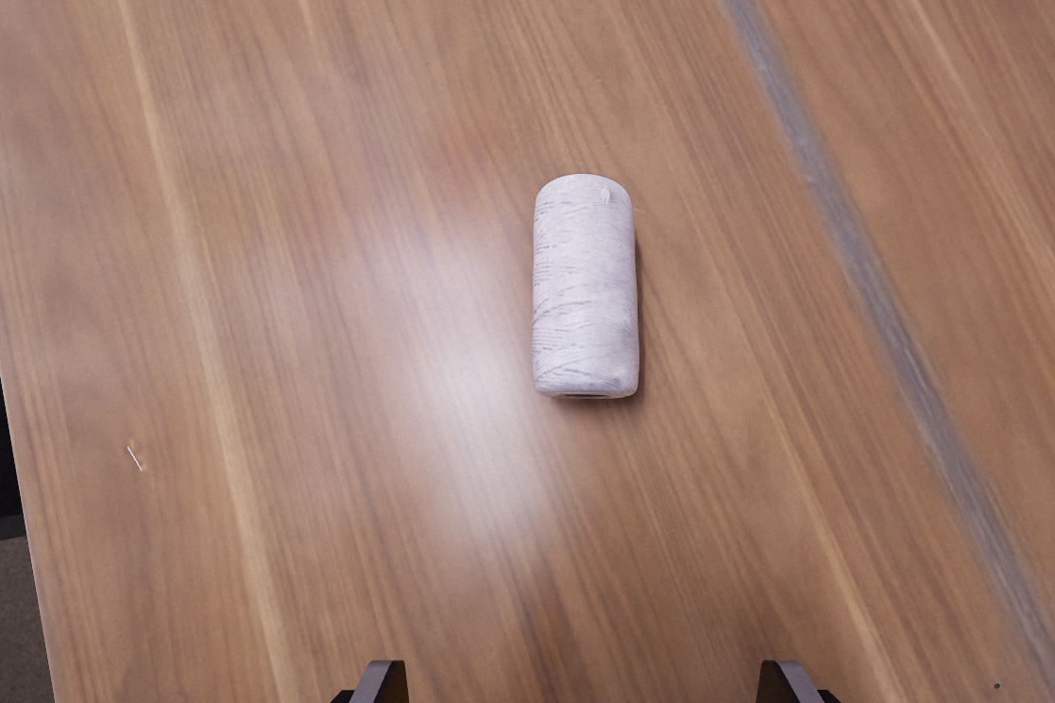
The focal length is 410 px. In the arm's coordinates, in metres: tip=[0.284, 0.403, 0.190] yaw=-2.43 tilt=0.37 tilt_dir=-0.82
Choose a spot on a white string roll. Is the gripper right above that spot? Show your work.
White string roll: at (606, 349)
Where the gripper would land: (574, 547)
Offset right in the image ≈ 0.012 m
Offset up in the image ≈ 0.092 m
Image right, in the arm's axes = (cos(yaw), sin(yaw)) = (cos(-2.43), sin(-2.43)) = (-0.757, -0.653)
Image up, in the arm's axes = (-sin(yaw), cos(yaw)) = (0.653, -0.757)
Move = offset right × image right + offset up × image up = 0.012 × (-0.757, -0.653) + 0.092 × (0.653, -0.757) = (0.051, -0.077) m
New position = tip + move = (0.284, 0.403) + (0.051, -0.077) = (0.335, 0.326) m
Distance to move = √(0.051² + (-0.077)²) = 0.092 m
Lined up (within 0.02 m)? 0.092 ≥ 0.02, so no
